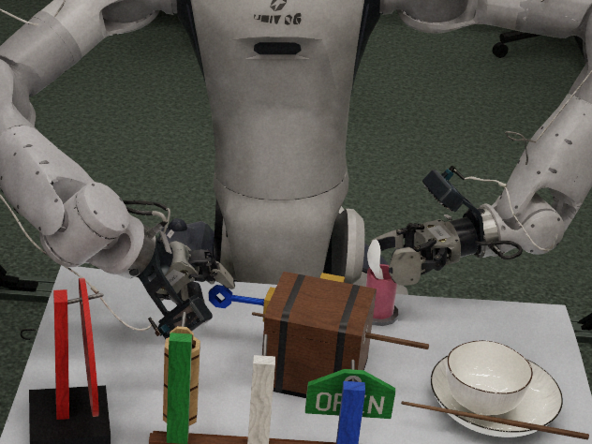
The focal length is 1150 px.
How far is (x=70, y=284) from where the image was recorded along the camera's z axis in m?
1.773

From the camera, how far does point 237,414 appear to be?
155.0 centimetres

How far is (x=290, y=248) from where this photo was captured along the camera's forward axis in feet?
6.176

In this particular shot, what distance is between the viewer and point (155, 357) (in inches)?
64.63

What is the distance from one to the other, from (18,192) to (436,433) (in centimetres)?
63.9

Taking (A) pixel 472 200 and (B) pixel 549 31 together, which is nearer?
(B) pixel 549 31

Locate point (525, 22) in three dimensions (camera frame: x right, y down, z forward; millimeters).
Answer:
(343, -299, 1731)

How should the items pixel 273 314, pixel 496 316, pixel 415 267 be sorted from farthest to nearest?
pixel 496 316, pixel 415 267, pixel 273 314

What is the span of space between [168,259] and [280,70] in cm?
36.4

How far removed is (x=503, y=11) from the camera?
1.728m

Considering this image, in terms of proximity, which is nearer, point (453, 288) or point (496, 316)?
point (496, 316)

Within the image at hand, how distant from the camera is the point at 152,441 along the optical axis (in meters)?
1.426

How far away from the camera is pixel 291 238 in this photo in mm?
1872

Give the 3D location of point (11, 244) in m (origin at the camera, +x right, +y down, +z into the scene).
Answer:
(-0.752, 0.061, 3.047)

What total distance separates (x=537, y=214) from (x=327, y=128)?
0.353 m

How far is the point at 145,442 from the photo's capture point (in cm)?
148.8

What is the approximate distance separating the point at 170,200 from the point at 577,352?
1.780 m
